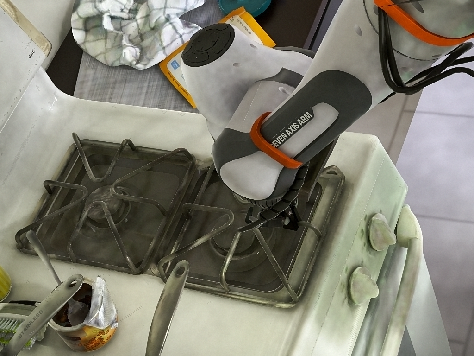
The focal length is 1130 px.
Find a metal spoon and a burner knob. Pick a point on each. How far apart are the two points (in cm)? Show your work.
Metal spoon: pixel (36, 242), depth: about 156.6 cm
Burner knob: pixel (356, 284), depth: about 154.6 cm
Gap across the image: about 44.5 cm
Depth gap = 156.6 - 154.6 = 2.0 cm
Total distance = sqrt(gap across the image^2 + depth gap^2) = sqrt(44.5^2 + 2.0^2) = 44.5 cm
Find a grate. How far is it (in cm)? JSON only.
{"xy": [332, 169], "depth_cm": 156.5}
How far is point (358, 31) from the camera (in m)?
1.052
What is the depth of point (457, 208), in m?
2.614
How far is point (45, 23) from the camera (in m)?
2.171
